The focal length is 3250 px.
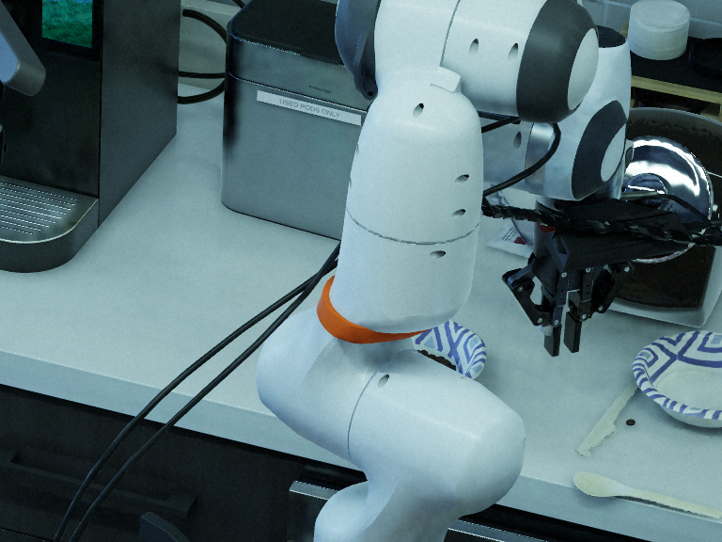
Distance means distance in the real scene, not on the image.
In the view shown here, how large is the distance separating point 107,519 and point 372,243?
0.849 metres

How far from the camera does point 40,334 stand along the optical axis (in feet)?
10.888

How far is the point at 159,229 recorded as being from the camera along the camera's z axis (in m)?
3.507

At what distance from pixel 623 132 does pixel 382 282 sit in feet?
1.616

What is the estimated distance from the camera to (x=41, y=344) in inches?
130.03

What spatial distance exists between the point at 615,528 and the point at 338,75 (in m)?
0.581

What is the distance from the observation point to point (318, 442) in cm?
275.0

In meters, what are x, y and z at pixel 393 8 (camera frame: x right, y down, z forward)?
(0.026, -0.211, 2.622)

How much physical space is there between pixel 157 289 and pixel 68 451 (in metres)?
0.198

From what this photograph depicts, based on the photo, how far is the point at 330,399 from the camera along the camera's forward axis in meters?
2.711

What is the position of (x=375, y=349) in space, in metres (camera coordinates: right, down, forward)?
(0.012, 0.065, 2.709)

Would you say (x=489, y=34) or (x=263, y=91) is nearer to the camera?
(x=489, y=34)

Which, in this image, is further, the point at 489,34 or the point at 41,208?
the point at 41,208

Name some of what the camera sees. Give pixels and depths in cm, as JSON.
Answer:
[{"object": "shallow round black lid", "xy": [720, 54], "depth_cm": 349.2}, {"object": "bowl", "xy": [715, 364], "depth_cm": 332.7}, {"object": "white round container", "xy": [648, 36], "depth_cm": 347.4}, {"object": "spoon", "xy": [592, 481], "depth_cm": 315.6}]

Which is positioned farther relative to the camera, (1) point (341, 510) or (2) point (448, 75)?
(1) point (341, 510)

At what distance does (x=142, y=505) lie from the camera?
10.844 feet

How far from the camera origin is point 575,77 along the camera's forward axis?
260.3 cm

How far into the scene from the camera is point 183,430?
3.279m
